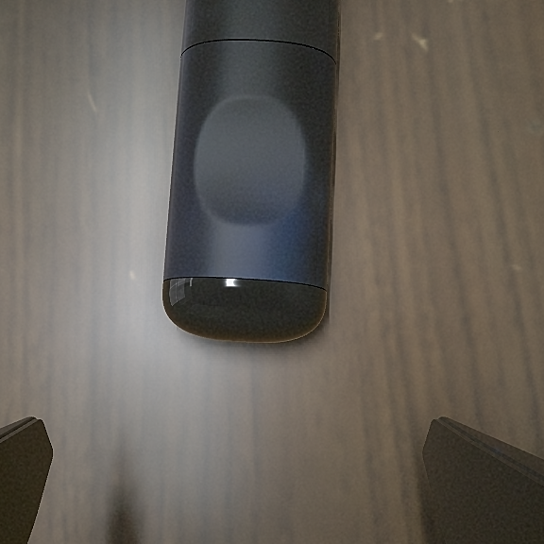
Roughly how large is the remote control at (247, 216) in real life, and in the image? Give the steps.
Physical size ≈ 7.5 cm
Endpoints: (241, 341), (257, 40)
Apparent size = √((257 - 241)² + (341 - 40)²) = 301 px
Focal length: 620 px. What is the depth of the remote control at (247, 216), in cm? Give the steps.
Depth = focal length × physical size / apparent size = 620 × 7.5 / 301 = 15.4 cm
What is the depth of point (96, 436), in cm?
16.1
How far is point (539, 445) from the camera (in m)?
0.16
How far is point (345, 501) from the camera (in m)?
0.16
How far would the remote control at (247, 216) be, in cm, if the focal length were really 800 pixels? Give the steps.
Depth = focal length × physical size / apparent size = 800 × 7.5 / 301 = 19.9 cm
